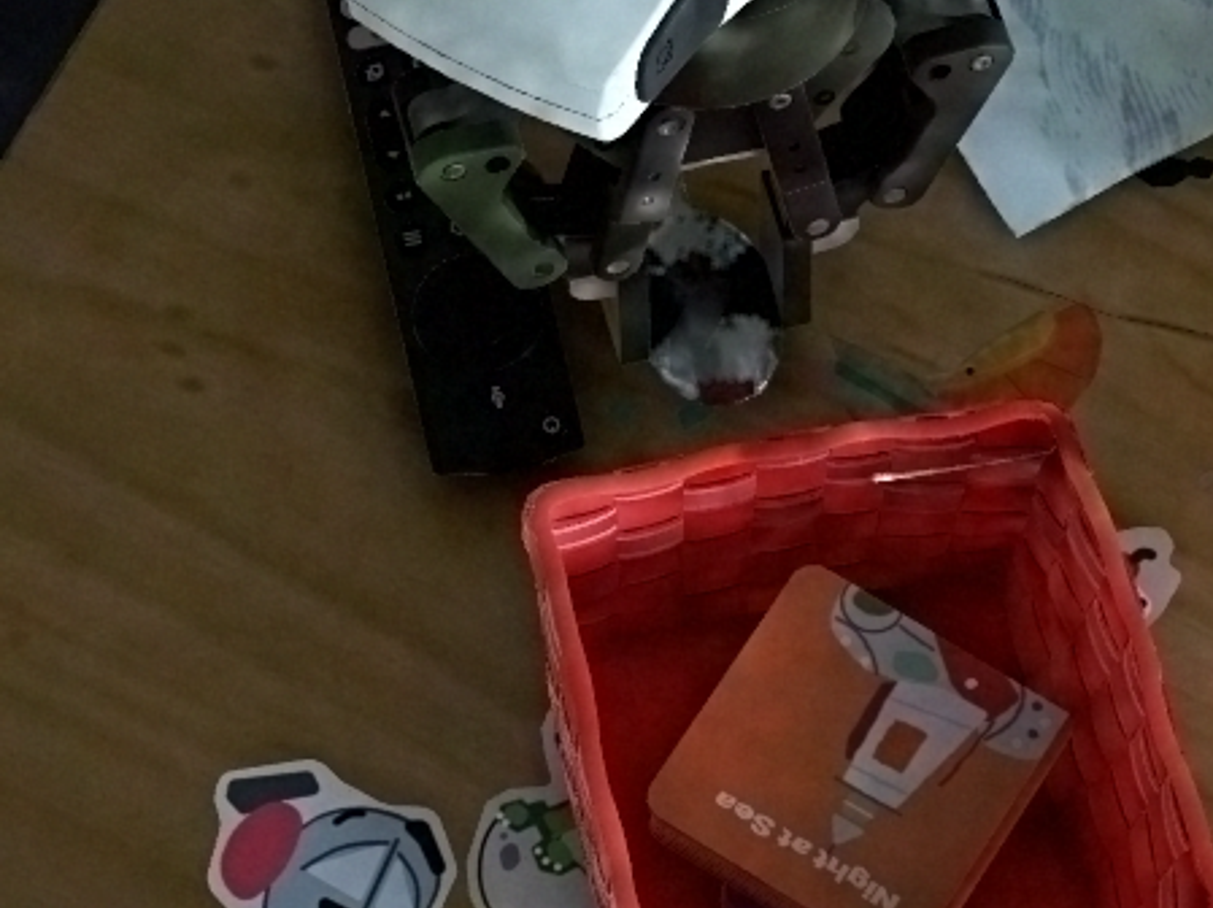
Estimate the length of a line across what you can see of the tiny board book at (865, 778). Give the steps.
Real size ~ 7.3 cm
Endpoints: (716, 687), (993, 857)
Size in the image = sqrt((993 - 716)**2 + (857 - 687)**2) = 325 px
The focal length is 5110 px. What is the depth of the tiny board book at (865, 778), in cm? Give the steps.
Distance = focal length * real size / size in the image = 5110 * 7.3 / 325 = 114.8 cm
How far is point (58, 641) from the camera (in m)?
1.184
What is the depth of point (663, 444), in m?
1.213
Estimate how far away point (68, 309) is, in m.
1.219
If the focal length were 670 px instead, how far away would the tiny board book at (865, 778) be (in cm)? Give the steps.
Distance = focal length * real size / size in the image = 670 * 7.3 / 325 = 15.0 cm
